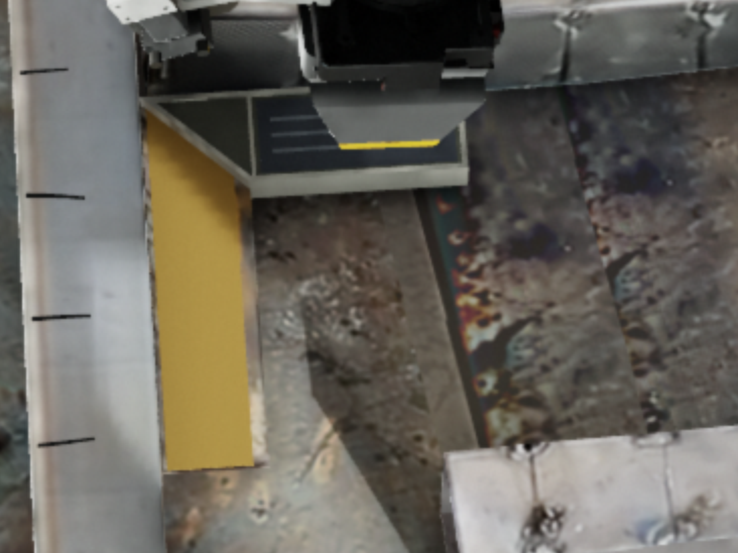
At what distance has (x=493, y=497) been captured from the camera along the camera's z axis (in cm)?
173.6

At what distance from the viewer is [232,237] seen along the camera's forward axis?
1.831 metres

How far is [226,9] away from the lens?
63.42 inches

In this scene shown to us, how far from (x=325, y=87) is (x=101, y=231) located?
7.88 inches

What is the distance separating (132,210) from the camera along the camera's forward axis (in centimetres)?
179.2

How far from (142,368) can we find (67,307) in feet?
0.124

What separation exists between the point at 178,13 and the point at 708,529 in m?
0.297

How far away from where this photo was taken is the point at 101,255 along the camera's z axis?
5.850 ft

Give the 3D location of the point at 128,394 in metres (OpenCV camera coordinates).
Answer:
(-0.089, 0.043, 1.757)

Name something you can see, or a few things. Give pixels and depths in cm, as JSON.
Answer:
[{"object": "grey rectangular beam", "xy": [99, 406], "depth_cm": 175.4}]

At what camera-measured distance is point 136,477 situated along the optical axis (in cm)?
174.1

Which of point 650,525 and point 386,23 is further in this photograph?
point 650,525

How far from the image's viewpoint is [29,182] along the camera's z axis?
5.896ft

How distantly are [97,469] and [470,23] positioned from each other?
25.4cm

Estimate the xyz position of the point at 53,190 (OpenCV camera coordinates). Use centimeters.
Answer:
(-11.9, -3.2, 179.6)

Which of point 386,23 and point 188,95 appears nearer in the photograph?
point 386,23

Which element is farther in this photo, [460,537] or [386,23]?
[460,537]

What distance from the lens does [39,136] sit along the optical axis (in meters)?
1.806
